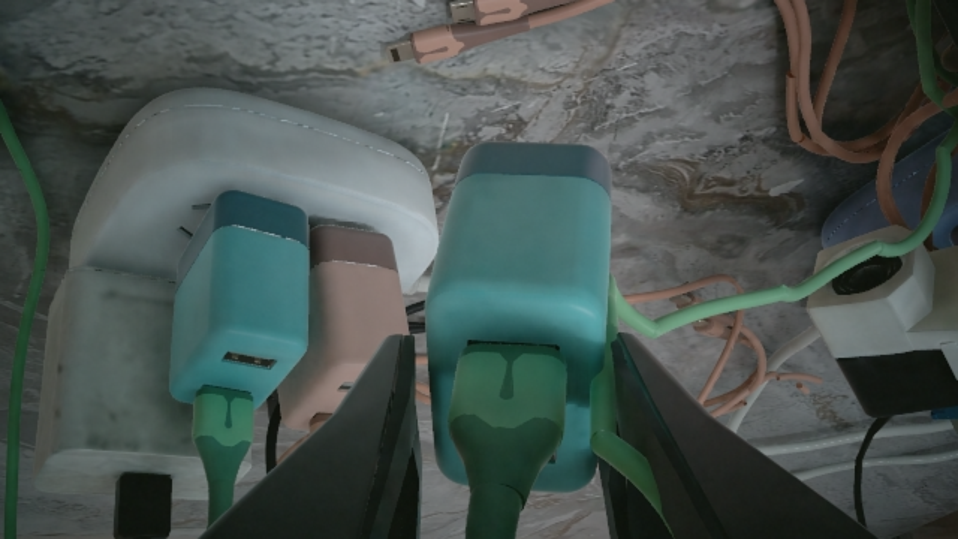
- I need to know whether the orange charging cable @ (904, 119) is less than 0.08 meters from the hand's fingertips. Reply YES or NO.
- NO
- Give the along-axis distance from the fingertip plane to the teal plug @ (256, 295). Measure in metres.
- Roughly 0.078 meters
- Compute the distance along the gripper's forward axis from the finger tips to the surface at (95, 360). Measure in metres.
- Roughly 0.083 meters
